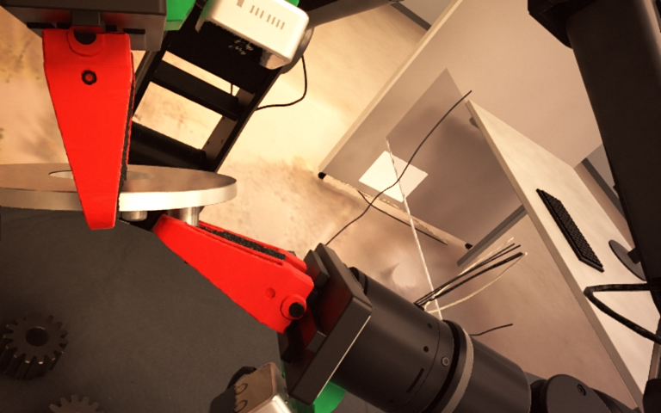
At what distance from the camera does the silver carrier plate at (133, 204) appear? Give it in millimetres. -> About 223mm from the camera.
Is the spot at pixel (253, 386) less than 400mm out from the lens? -> Yep
Guess how far the spot at pixel (20, 120) is from the lens. Give it in millimetres. -> That's 1819mm.
Need depth of the keyboard at (567, 221) from the camera. Give it in millimetres. -> 1903mm or so.
depth of the spot at pixel (42, 6)
Give it in millimetres. -> The camera is 170mm from the spot at pixel (42, 6).
